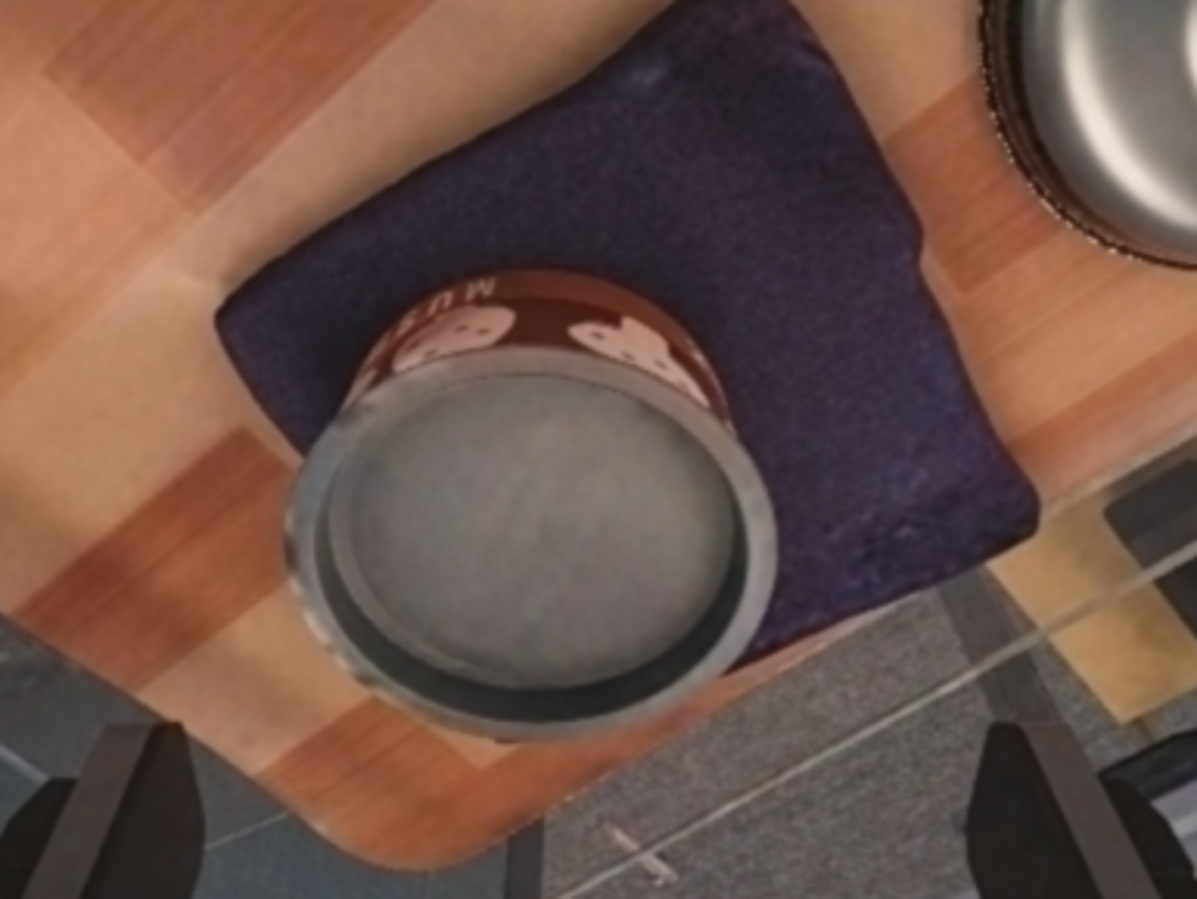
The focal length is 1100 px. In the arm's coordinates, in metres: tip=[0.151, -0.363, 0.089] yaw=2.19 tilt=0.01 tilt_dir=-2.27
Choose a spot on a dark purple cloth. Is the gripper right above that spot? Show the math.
Dark purple cloth: pixel (769, 287)
Where the gripper would land: (581, 543)
Offset right in the picture ≈ 0.028 m
Offset up in the picture ≈ 0.028 m
Picture right, in the arm's axes = (cos(yaw), sin(yaw)) = (cos(2.19), sin(2.19)) = (-0.580, 0.814)
Picture up, in the arm's axes = (-sin(yaw), cos(yaw)) = (-0.814, -0.580)
Move = offset right × picture right + offset up × picture up = 0.028 × (-0.580, 0.814) + 0.028 × (-0.814, -0.580) = (-0.039, 0.007) m
Target = tip + move = (0.151, -0.363) + (-0.039, 0.007) = (0.112, -0.356) m
Distance to move = √((-0.039)² + 0.007²) = 0.040 m
Lined up (within 0.02 m)? 0.040 ≥ 0.02, so no
